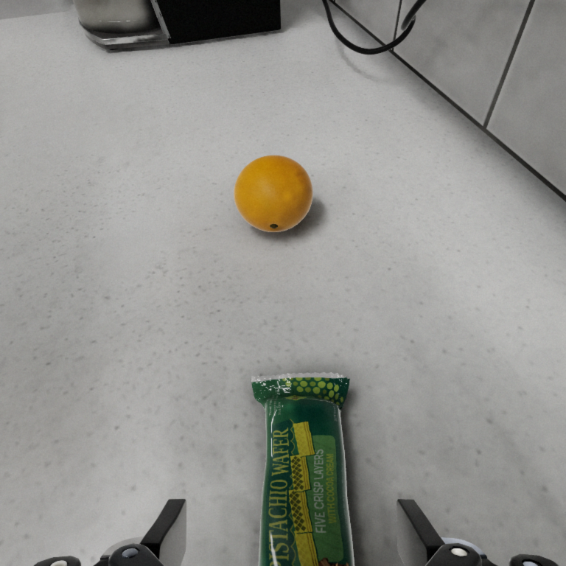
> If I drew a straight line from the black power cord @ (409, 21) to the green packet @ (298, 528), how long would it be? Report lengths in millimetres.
402 millimetres.
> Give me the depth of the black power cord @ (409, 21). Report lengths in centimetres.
37.2 centimetres.
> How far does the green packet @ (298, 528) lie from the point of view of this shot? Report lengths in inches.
7.2 inches.
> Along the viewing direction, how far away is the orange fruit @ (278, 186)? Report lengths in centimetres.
29.8 centimetres.
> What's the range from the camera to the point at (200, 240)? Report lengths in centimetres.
33.4 centimetres.
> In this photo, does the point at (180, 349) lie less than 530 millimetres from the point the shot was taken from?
Yep.
